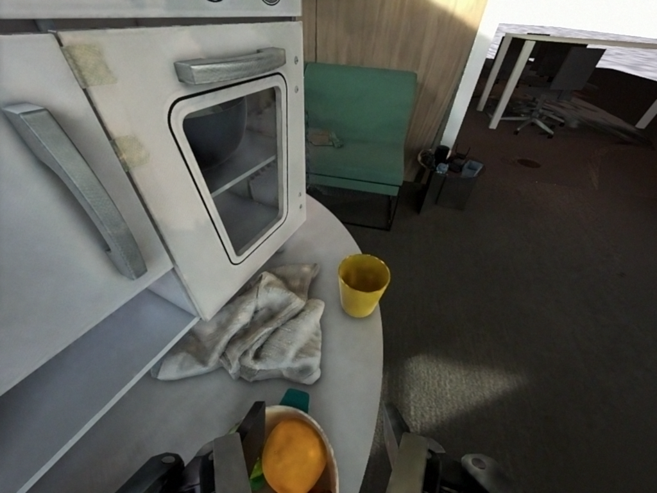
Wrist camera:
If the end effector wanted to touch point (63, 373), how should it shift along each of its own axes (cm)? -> left: 27.7 centimetres, down: 3.1 centimetres, forward: 12.6 centimetres
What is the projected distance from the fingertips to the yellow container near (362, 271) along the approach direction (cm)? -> 27.8 centimetres
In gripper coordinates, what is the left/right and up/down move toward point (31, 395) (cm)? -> left: 29.3 centimetres, down: 4.6 centimetres
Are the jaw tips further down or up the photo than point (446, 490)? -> up
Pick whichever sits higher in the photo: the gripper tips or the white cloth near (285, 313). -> the white cloth near (285, 313)
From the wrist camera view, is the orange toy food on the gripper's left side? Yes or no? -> yes
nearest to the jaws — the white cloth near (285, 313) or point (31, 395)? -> the white cloth
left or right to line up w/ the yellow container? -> right
